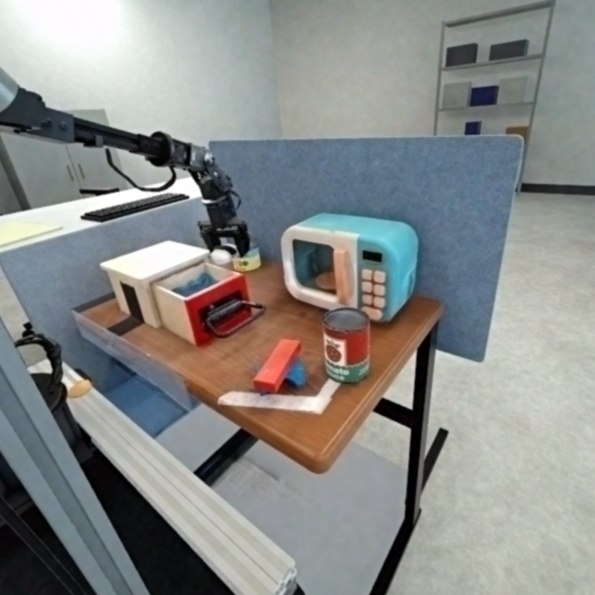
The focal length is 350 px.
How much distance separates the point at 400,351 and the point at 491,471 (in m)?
0.79

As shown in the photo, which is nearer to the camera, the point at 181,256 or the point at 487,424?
the point at 181,256

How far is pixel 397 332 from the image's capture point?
21.53 inches

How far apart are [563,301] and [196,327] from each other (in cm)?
199.6

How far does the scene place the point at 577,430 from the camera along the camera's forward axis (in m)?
1.10

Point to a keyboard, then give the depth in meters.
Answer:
(133,207), 1.223 meters

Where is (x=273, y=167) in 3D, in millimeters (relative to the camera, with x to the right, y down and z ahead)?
(-50, -281, 743)

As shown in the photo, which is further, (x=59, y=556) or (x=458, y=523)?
(x=458, y=523)

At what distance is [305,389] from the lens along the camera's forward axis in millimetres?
455

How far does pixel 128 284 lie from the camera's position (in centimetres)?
62.8

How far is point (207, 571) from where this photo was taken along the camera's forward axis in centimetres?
30.9

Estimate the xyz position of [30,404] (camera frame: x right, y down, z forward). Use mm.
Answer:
(-108, 43, 146)

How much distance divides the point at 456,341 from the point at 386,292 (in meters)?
0.22

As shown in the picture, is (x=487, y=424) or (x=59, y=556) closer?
(x=59, y=556)

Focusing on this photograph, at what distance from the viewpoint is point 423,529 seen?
0.90 meters

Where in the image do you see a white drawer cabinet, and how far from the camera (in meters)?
[172,258], 0.647 meters

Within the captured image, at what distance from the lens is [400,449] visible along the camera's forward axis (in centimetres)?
111.8

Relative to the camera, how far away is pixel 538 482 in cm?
97.5

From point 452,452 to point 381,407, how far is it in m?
0.48
